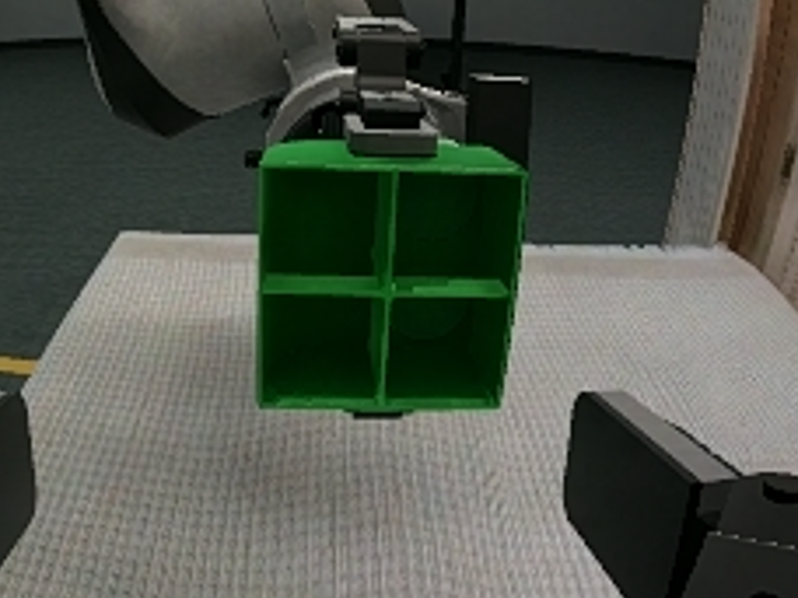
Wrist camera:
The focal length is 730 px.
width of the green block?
66 millimeters.
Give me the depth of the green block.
208 millimeters.
